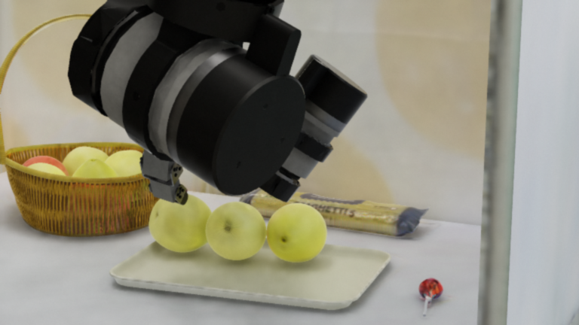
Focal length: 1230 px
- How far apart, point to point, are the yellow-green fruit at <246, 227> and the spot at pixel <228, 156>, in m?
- Close to 0.64 m.
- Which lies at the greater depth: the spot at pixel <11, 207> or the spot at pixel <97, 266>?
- The spot at pixel <11, 207>, I'd say.
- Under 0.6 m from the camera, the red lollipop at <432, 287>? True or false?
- False
